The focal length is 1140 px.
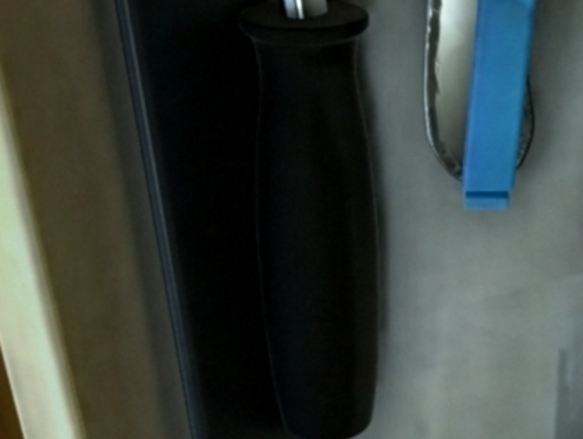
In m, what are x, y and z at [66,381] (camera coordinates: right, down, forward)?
(-0.042, 0.030, 0.218)

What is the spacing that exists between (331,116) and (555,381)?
10.1 cm

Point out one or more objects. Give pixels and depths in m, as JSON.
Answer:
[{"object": "small blue clip", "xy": [489, 94], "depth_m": 0.259}, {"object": "sharpening steel", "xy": [333, 259], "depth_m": 0.271}]

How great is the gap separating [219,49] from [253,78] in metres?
0.015

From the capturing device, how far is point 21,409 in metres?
0.222

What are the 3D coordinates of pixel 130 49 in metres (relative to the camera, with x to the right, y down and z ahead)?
(-0.032, -0.033, 0.240)

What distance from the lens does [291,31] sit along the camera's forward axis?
25.0 cm

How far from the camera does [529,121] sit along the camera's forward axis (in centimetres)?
27.2

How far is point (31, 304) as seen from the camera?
212mm

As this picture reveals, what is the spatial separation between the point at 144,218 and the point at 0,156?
7.1 centimetres

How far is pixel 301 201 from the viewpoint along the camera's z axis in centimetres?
26.6

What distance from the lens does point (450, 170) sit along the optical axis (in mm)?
280

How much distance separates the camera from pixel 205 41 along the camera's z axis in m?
0.257

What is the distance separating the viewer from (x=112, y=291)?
244mm

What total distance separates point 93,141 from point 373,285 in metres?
0.079
